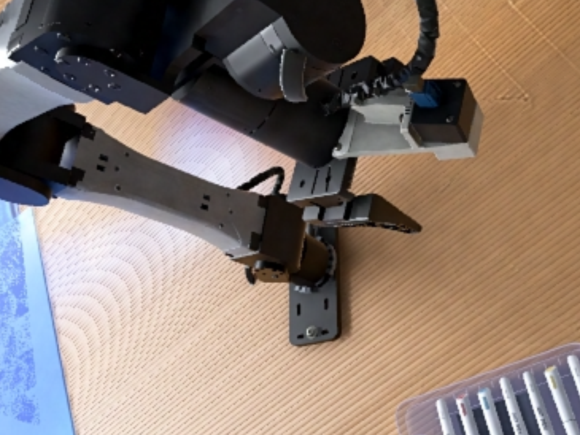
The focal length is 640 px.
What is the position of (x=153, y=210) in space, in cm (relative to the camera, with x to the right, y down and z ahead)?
(-12.8, -0.6, 62.3)

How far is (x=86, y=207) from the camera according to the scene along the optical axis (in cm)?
114.2

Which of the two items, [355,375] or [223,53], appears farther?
[355,375]

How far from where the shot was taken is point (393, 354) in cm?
70.4

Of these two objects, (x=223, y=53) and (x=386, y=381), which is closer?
(x=223, y=53)

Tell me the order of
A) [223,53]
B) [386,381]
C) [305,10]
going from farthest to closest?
[386,381] > [223,53] > [305,10]

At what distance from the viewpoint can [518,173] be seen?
69.5 centimetres

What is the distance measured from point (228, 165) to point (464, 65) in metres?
0.377

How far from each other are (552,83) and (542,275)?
0.751ft

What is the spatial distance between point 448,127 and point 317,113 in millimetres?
89

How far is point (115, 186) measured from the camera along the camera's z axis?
594 millimetres

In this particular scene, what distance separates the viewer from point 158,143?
1.090 meters

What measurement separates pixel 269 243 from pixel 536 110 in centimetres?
33.9

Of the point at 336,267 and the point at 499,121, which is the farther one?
the point at 336,267

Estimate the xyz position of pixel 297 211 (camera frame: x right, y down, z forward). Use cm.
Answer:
(0.9, -0.5, 70.0)

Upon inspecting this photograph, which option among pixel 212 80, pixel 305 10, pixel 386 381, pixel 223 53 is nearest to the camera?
pixel 305 10

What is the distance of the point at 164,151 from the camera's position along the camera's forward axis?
1073 mm

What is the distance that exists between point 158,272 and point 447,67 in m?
0.511

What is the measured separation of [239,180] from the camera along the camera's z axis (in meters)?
0.950

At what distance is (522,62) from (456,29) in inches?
4.39

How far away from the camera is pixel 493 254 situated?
0.677 meters

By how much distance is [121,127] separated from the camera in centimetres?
116.5

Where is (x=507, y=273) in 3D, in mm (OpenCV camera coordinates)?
(233, 60, 660)
